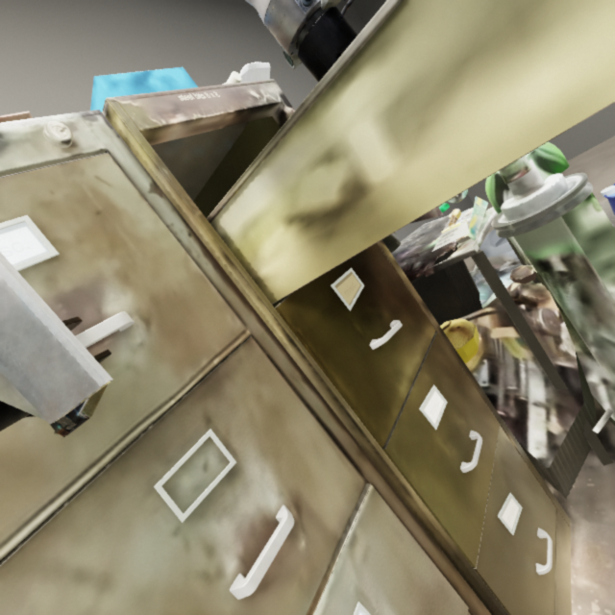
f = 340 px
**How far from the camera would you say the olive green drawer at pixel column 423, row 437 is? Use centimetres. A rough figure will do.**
70 cm

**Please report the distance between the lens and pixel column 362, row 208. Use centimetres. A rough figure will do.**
41 cm

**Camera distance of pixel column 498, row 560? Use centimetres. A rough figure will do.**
73 cm

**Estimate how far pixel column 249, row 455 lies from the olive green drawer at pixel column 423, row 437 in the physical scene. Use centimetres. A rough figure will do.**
40 cm

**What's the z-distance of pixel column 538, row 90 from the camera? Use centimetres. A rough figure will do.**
28 cm

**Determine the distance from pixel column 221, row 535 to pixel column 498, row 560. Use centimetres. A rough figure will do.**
65 cm

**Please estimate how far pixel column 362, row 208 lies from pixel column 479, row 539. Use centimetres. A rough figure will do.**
73 cm

